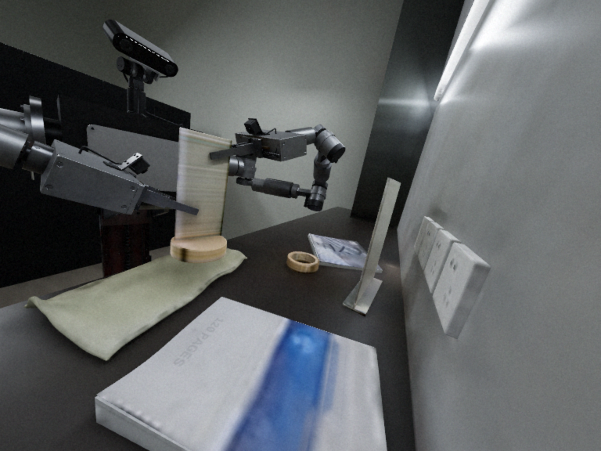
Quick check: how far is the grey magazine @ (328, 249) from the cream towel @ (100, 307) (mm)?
653 mm
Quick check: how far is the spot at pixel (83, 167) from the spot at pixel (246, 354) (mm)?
302 mm
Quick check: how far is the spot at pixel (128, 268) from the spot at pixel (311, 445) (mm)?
916 mm
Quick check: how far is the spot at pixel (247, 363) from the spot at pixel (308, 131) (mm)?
507 mm
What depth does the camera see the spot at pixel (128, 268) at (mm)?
813 mm
